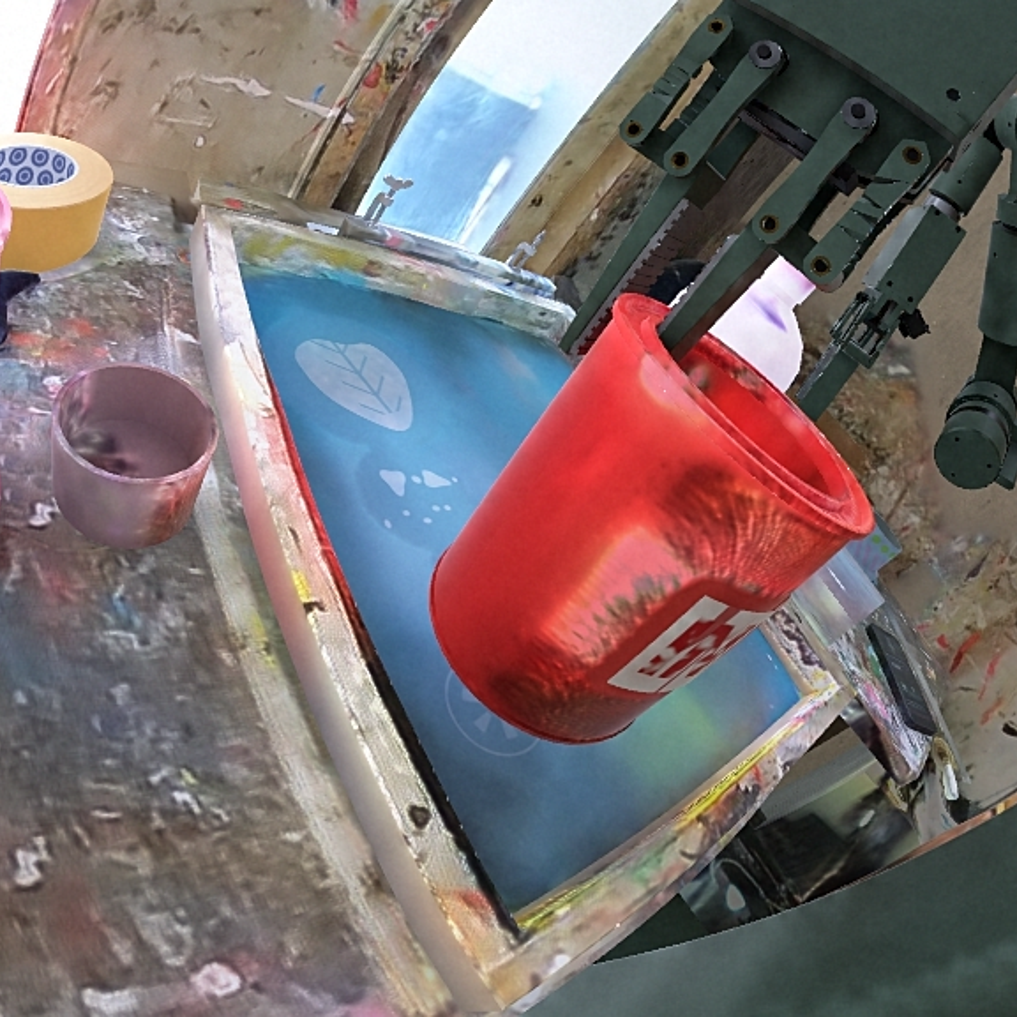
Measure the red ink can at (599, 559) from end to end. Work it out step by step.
True size ~ 16.8 cm
Opposite edges: (469, 690), (774, 385)
Size in the image = sqrt((774 - 469)**2 + (690 - 385)**2) = 431 px
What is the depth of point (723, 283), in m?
0.178
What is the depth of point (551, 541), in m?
0.184
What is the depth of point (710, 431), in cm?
14.8
